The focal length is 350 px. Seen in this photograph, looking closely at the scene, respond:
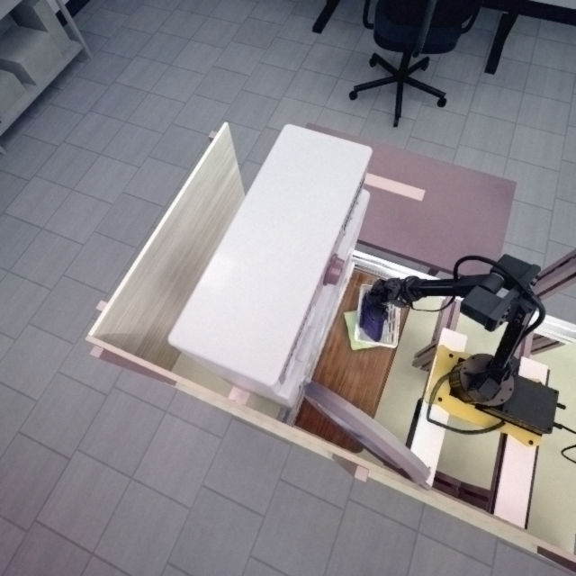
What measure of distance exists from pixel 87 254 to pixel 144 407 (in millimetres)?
956

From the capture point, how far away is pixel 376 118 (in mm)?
2341

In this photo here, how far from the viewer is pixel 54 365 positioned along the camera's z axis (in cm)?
177.6

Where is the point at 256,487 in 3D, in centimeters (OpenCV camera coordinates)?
(-13.7, 87.8, 154.1)

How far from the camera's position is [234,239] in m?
0.469

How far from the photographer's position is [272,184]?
19.74 inches

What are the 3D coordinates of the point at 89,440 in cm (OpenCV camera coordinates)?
(-92.8, 71.3, 163.6)

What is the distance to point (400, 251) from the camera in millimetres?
1134

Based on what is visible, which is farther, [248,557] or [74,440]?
[74,440]

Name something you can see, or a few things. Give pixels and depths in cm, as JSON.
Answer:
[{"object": "washing machine dial", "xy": [330, 274], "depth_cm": 48.9}, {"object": "white basket", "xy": [364, 337], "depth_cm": 88.7}, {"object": "washing machine door", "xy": [381, 440], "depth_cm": 50.1}]

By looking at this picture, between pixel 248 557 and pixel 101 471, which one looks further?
pixel 101 471

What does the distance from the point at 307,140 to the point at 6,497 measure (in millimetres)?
2007

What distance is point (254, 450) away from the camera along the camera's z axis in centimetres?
159.7

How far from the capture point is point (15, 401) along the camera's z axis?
5.623 feet

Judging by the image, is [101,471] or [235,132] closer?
[101,471]

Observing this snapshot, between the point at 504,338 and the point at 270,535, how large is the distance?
140.6cm

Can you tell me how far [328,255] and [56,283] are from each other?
2.012m

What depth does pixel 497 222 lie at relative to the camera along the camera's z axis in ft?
3.817
